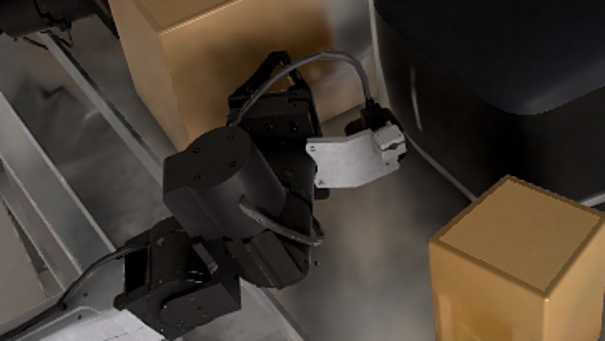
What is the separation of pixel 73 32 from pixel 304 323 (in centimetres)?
47.6

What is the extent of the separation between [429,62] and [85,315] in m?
0.33

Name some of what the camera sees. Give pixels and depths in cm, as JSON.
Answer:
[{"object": "small carton", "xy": [526, 310], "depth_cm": 74.4}, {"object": "bulky black container", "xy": [514, 50], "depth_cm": 83.6}]

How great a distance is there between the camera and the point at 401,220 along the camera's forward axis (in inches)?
38.32

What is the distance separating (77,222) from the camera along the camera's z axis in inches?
84.91

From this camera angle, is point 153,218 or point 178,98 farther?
point 153,218

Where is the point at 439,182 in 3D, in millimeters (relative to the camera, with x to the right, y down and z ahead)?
(121, 10, 998)

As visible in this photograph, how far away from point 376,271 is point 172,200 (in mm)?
221

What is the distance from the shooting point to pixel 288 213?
2.743ft

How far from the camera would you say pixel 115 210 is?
62.63 inches

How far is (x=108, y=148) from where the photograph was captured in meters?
1.68

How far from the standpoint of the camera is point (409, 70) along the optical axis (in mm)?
925

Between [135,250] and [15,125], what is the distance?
1.58 metres

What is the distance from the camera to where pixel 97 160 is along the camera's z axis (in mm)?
1667

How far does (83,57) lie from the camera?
1.19 meters

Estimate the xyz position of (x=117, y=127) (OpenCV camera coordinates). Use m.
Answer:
(-0.183, -0.043, 1.139)

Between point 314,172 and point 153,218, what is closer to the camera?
point 314,172
